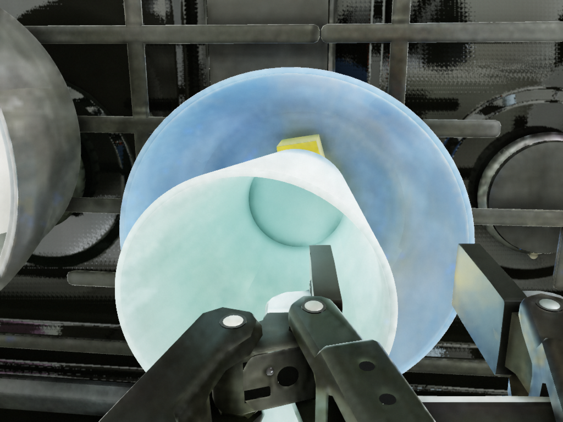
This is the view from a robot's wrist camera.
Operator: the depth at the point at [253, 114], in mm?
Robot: approximately 291 mm
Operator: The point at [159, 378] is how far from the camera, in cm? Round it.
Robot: approximately 10 cm
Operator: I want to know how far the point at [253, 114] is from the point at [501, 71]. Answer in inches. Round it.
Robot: approximately 7 in
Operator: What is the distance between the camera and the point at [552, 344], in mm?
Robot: approximately 99 mm
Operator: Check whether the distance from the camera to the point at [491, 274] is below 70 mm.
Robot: nope
